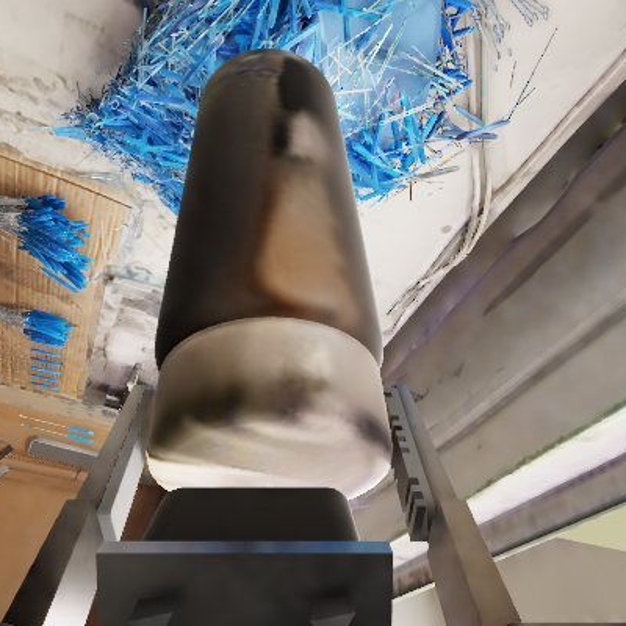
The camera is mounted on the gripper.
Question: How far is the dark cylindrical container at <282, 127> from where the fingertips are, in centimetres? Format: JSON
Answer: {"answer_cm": 10.6}

